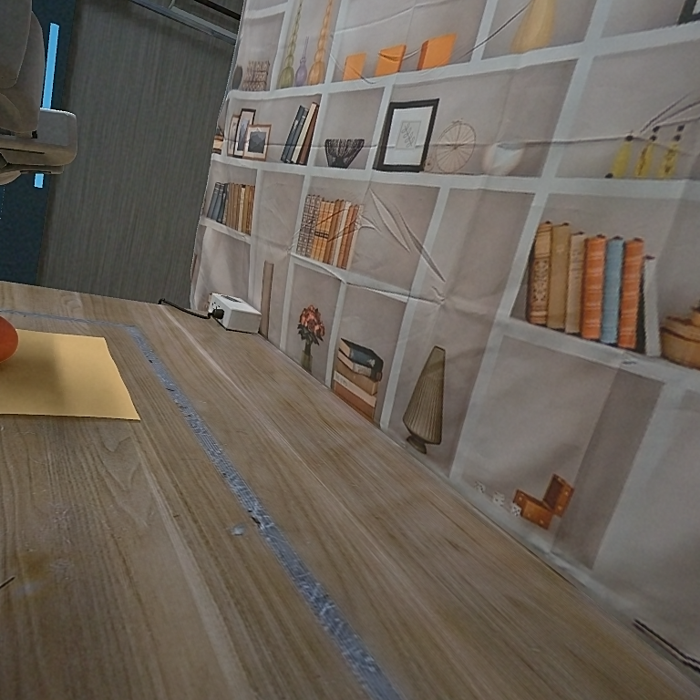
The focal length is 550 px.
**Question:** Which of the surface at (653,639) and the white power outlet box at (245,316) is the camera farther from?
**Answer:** the white power outlet box at (245,316)

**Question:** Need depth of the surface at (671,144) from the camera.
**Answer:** 502 millimeters

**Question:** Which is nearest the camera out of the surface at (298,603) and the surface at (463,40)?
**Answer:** the surface at (298,603)

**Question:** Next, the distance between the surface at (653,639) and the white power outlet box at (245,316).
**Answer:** 875 millimeters

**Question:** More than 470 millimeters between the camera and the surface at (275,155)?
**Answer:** yes

